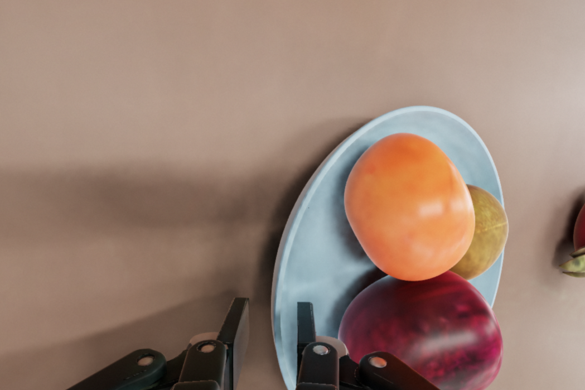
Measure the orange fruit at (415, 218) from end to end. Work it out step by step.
Real size ≈ 6.9 cm
Edge pixels: (372, 144), (446, 271)
Size in pixels = √((446 - 372)² + (271 - 144)²) = 147 px
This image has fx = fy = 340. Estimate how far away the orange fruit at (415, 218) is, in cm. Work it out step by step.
Distance = focal length × real size / size in pixels = 340 × 6.9 / 147 = 16.0 cm
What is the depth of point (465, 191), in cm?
15.3
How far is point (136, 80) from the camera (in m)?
0.137
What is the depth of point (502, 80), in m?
0.285
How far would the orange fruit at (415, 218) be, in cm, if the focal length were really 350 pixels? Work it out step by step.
Distance = focal length × real size / size in pixels = 350 × 6.9 / 147 = 16.4 cm
